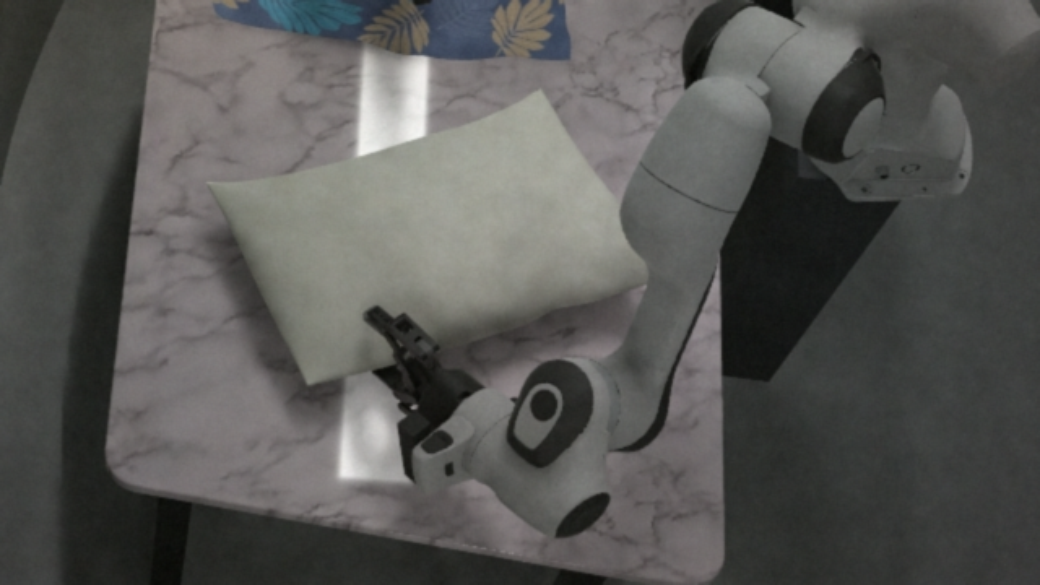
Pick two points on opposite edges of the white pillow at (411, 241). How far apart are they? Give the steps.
Physical size ≈ 42.1 cm
Edge pixels: (257, 285), (607, 187)
Apparent size = sqrt((607 - 257)^2 + (285 - 187)^2) = 363 px
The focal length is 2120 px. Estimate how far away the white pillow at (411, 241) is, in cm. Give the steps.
Depth = focal length * physical size / apparent size = 2120 * 42.1 / 363 = 245.9 cm
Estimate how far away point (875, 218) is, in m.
2.69
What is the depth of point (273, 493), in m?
2.30
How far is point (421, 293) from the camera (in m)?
2.33
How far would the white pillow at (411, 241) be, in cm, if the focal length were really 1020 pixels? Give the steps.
Depth = focal length * physical size / apparent size = 1020 * 42.1 / 363 = 118.3 cm
